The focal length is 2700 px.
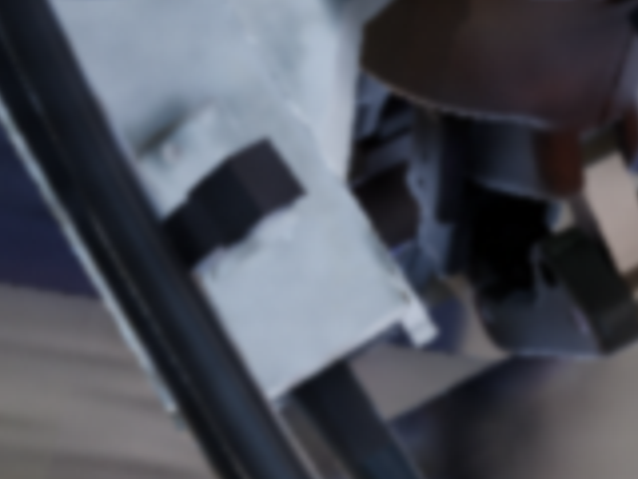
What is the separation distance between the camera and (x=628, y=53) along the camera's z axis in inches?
17.73

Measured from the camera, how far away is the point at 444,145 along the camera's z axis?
497mm

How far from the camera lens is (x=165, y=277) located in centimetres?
22.2

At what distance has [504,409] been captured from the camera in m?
0.55

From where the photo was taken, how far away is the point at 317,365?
383 millimetres

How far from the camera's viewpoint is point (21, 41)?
0.738 ft

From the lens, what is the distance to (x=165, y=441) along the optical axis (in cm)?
145.3

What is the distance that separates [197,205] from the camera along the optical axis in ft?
0.73

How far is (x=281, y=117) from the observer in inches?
15.44
